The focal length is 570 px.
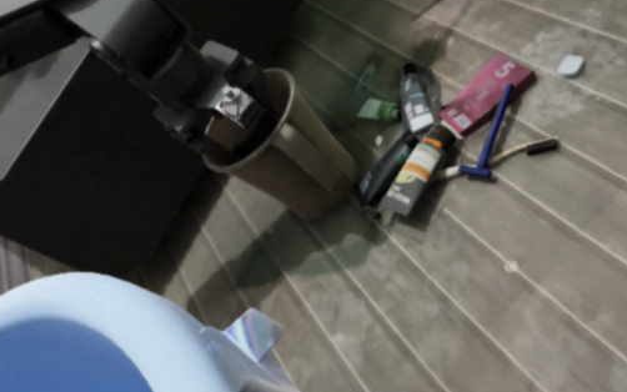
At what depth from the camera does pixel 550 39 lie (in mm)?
655

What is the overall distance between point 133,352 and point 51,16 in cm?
46.9

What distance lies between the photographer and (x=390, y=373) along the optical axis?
21.86 inches

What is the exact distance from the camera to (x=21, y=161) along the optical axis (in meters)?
0.769

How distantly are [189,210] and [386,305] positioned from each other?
0.469 metres

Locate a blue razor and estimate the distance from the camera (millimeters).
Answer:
(510, 88), 624 millimeters

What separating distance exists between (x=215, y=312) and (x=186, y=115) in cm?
29.1

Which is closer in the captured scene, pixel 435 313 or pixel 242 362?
pixel 242 362

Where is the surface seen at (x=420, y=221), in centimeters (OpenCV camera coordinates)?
(12.2, 3.0, 63.7)

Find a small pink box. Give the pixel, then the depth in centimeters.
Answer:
[467, 112], 66.2 centimeters

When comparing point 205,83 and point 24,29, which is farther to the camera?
point 205,83

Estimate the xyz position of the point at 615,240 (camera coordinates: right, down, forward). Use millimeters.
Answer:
(269, 39, 474)

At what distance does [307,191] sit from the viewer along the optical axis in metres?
0.711

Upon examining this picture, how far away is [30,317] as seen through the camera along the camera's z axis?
26.3cm

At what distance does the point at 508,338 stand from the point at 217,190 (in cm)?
57.8

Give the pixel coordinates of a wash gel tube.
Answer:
(415, 179)

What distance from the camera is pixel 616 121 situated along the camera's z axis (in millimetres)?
538

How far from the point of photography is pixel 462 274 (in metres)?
0.562

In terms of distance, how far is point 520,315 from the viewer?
19.52 inches

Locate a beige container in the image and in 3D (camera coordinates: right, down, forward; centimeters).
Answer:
(305, 154), at (-0.5, -4.3, 64.9)

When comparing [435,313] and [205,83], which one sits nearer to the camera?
[435,313]
